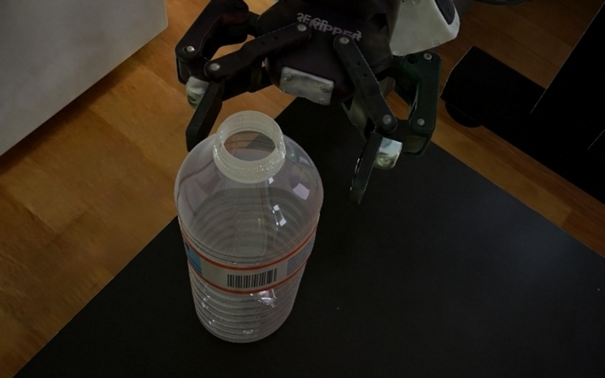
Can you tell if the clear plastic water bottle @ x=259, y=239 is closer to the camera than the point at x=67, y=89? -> Yep
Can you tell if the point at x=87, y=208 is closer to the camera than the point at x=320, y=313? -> Nope
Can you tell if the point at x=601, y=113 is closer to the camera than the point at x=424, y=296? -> Nope
